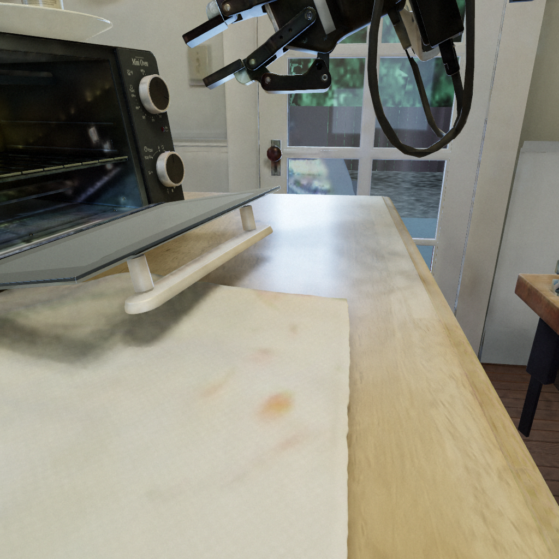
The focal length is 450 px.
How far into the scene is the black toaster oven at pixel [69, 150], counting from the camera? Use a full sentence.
The photo places the black toaster oven at pixel [69, 150] at a depth of 551 millimeters.
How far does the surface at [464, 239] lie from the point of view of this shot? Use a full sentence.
Judging by eye, the surface at [464, 239] is 1748 millimeters from the camera.
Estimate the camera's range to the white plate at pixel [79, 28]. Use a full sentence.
The z-distance from the camera to the white plate at pixel [79, 28] is 410 millimeters.
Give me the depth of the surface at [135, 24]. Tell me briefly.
The depth of the surface at [135, 24] is 1610 millimeters.
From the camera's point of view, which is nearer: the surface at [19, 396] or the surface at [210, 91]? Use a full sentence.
Weighing the surface at [19, 396] against the surface at [210, 91] for camera distance, the nearer is the surface at [19, 396].
